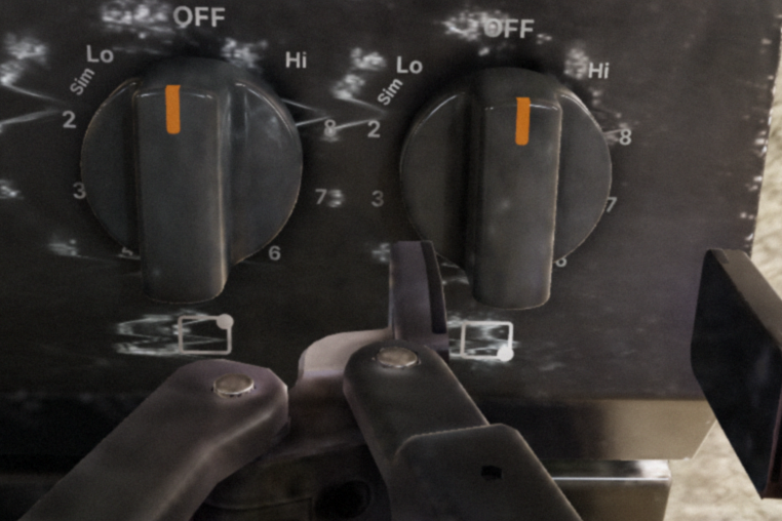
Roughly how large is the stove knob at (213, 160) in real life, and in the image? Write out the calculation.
True span ≈ 5.1 cm
Endpoints: (105, 228), (290, 113)
Span in the image = √((290 - 105)² + (228 - 113)²) = 218 px
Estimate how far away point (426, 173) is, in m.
0.247
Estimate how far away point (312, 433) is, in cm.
11.8
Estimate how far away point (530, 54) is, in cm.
25.6
